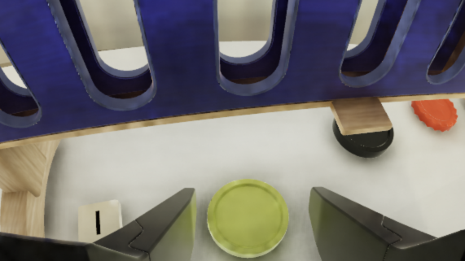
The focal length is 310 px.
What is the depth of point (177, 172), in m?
0.14
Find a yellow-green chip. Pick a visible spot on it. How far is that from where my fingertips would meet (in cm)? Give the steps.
Where the fingertips would meet: pixel (253, 201), depth ≈ 11.2 cm
Yellow-green chip: pixel (247, 222), depth ≈ 11.8 cm
Ahead = object depth - fingertip depth = 11.8 - 11.2 = 0.6 cm
Right of the fingertips ≈ -0.1 cm
Down from the fingertips ≈ 0.9 cm
Total distance = √(ahead² + right² + down²) = √(0.6² + (-0.1)² + 0.9²) = 1.1 cm
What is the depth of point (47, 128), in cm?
8.6
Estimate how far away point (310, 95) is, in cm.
8.9
